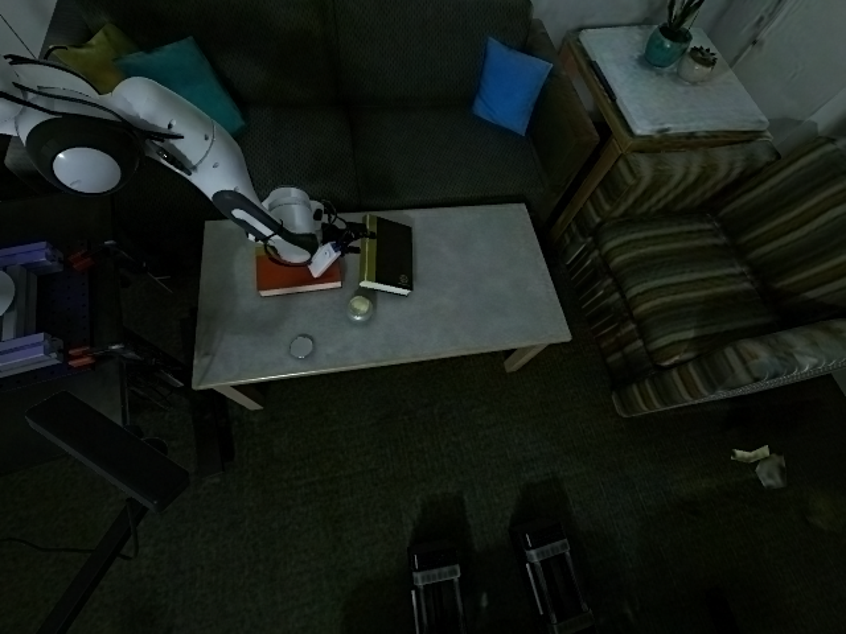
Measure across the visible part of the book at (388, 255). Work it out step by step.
Actual size ≈ 17.0 cm
Edge pixels: (359, 254), (412, 256)
Size in pixels = sqrt((412 - 359)^2 + (256 - 254)^2) = 53 px
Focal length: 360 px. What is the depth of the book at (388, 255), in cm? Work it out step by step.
Depth = focal length * actual size / size in pixels = 360 * 17.0 / 53 = 115.5 cm
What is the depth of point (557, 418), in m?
1.502
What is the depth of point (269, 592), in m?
1.161
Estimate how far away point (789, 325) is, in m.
1.275
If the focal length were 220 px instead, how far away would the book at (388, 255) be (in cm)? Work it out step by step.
Depth = focal length * actual size / size in pixels = 220 * 17.0 / 53 = 70.6 cm
